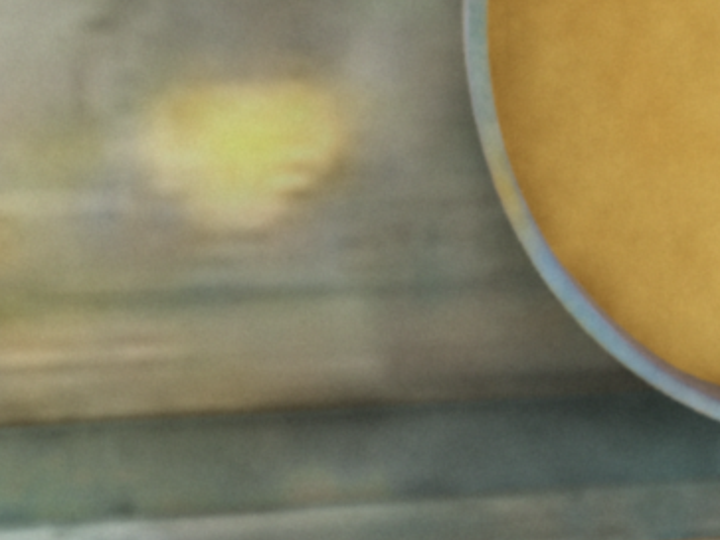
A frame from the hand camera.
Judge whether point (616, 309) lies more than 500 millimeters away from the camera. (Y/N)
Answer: N.
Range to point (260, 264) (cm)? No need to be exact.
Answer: 30 centimeters.
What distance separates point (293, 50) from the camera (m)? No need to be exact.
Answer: 0.29 meters.
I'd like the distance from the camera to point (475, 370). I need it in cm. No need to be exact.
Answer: 31 centimeters.
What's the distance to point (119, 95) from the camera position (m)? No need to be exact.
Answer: 0.29 meters.
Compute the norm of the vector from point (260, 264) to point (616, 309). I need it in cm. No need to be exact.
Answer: 7 centimeters.
